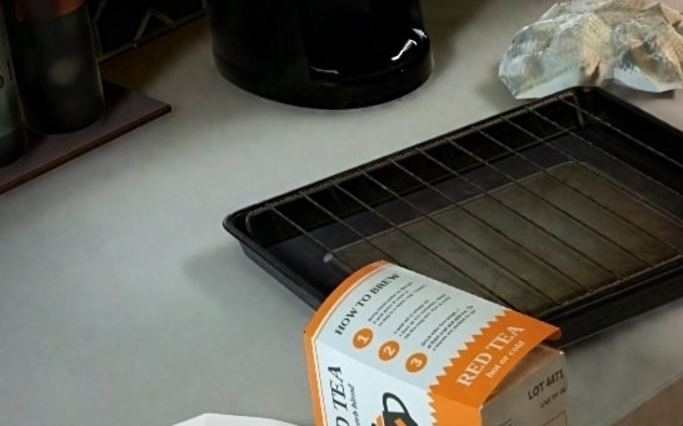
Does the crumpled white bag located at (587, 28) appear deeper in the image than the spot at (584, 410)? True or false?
true

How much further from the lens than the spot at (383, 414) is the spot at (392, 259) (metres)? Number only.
0.21

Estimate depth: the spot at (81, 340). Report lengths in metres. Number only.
1.53

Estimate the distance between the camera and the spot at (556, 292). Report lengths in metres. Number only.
1.50

